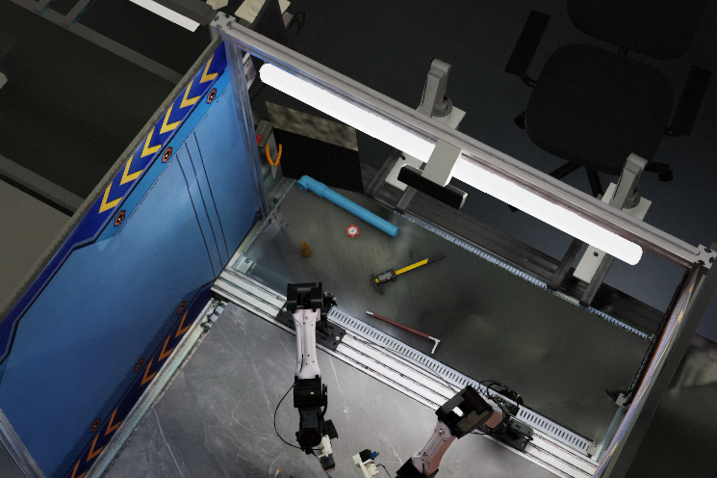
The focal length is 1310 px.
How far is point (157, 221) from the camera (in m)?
3.29
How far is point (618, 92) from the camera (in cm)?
462.4
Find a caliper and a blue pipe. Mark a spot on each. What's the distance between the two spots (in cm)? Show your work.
Caliper: pixel (389, 274), depth ≈ 388.9 cm
Blue pipe: pixel (349, 207), depth ≈ 397.2 cm
Offset in the image plane ≈ 23.1 cm
Depth offset = 397.2 - 388.9 = 8.3 cm
Distance = √(offset in the image plane² + depth offset²) = √(23.1² + 8.3²) = 24.5 cm
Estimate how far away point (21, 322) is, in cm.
286.0
